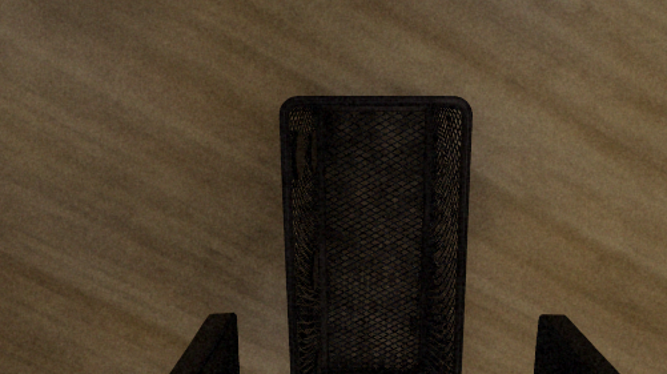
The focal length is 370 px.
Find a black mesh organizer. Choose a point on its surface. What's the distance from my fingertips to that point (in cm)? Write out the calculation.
Where the fingertips would meet: pixel (385, 315), depth ~ 11.9 cm
Black mesh organizer: pixel (312, 326), depth ~ 16.2 cm
Forward = object depth - fingertip depth = 16.2 - 11.9 = 4.3 cm
Right of the fingertips ~ -3.0 cm
Down from the fingertips ~ 2.3 cm
Total distance = sqrt(forward**2 + right**2 + down**2) = sqrt(4.3**2 + (-3.0)**2 + 2.3**2) = 5.7 cm
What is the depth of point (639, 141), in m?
0.18
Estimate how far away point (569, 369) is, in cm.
9.0
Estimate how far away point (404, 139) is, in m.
0.18
